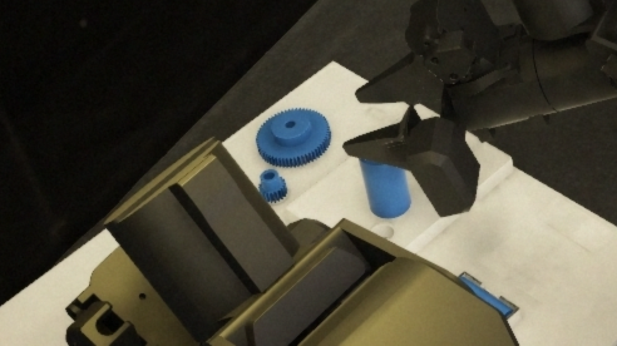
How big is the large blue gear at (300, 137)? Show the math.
Physical size: about 6.3 cm
Opposite edges: (255, 137), (330, 137)
Size in pixels = 330 - 255 = 75 px
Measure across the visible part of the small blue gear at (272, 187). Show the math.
Physical size: about 2.5 cm
Opposite edges: (267, 170), (277, 200)
Size in pixels = sqrt((277 - 267)^2 + (200 - 170)^2) = 32 px
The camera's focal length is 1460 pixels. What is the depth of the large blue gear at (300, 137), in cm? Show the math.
Distance = focal length * physical size / size in pixels = 1460 * 6.3 / 75 = 122.6 cm
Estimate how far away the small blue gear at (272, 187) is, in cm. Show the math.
Distance = focal length * physical size / size in pixels = 1460 * 2.5 / 32 = 114.1 cm
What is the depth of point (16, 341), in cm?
111.7
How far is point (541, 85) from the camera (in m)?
0.994
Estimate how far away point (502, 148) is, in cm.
118.1
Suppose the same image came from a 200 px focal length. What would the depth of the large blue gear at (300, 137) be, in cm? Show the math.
Distance = focal length * physical size / size in pixels = 200 * 6.3 / 75 = 16.8 cm
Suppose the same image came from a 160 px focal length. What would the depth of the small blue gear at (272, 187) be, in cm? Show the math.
Distance = focal length * physical size / size in pixels = 160 * 2.5 / 32 = 12.5 cm
